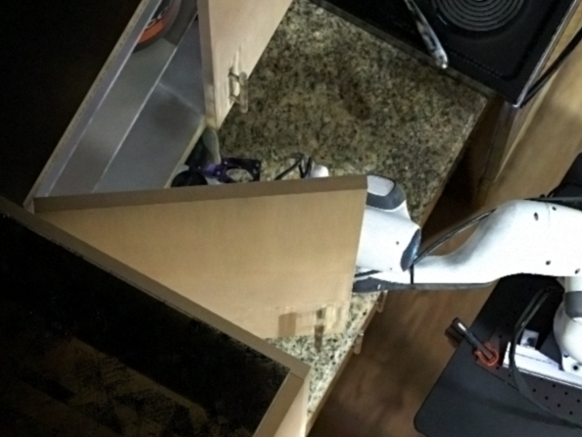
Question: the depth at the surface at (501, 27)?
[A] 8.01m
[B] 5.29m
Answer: B

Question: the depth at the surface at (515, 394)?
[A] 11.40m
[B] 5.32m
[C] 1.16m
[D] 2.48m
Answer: B

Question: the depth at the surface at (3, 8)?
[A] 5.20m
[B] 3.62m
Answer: B

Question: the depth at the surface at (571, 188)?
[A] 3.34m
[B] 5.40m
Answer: B

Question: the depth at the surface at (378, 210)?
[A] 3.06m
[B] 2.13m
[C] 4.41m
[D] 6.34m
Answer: C

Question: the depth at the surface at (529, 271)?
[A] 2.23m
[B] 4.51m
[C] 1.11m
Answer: B

